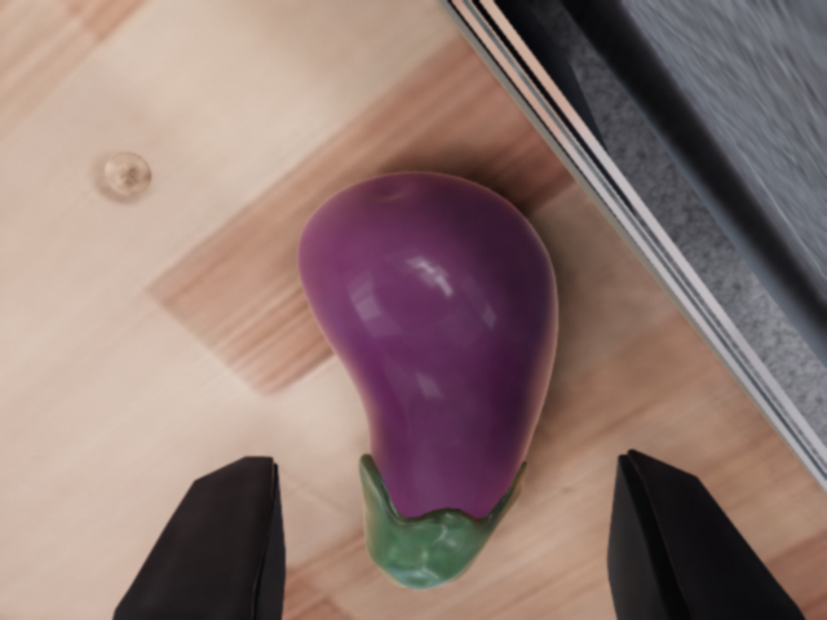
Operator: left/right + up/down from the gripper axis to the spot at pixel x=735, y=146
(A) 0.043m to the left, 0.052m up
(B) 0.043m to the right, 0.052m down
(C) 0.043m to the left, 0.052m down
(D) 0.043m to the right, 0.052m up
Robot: (D)
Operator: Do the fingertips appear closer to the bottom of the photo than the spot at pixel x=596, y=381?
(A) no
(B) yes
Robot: (B)
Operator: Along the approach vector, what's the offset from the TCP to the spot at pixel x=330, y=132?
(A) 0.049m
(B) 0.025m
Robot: (B)
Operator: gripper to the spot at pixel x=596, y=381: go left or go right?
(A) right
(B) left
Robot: (A)
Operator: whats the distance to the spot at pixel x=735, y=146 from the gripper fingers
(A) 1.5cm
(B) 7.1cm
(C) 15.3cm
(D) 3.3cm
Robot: (B)
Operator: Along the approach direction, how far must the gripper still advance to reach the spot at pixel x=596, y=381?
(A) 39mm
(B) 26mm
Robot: (B)
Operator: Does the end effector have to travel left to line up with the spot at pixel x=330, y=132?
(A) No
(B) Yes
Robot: (B)
